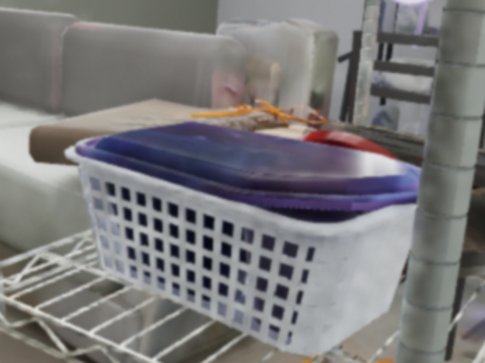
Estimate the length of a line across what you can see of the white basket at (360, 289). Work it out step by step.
Actual size ≈ 25.8 cm
Edges: (92, 234), (396, 285)
Apparent size = sqrt((396 - 92)^2 + (285 - 234)^2) = 308 px
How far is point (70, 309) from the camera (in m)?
1.736
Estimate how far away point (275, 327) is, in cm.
50.7
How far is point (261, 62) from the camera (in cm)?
196.3
